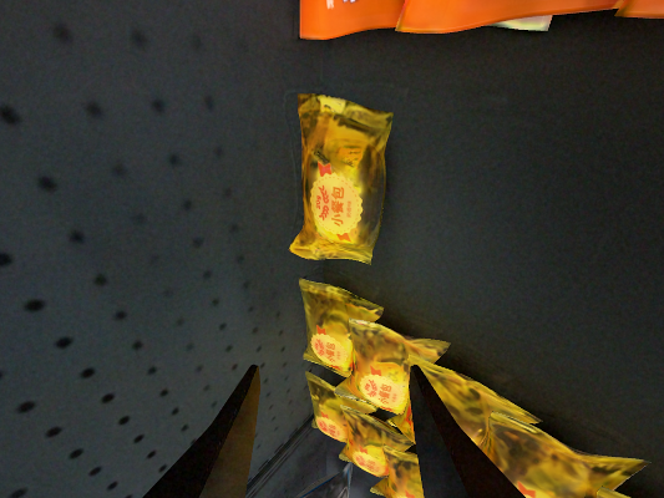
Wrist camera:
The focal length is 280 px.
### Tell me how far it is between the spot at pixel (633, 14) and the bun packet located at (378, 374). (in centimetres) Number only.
22.6

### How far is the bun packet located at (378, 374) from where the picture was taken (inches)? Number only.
8.7

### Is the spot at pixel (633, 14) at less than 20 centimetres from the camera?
Yes

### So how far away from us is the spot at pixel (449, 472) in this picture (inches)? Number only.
3.0

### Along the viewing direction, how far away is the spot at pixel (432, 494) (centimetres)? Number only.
8.8

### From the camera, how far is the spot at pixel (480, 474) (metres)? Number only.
0.071

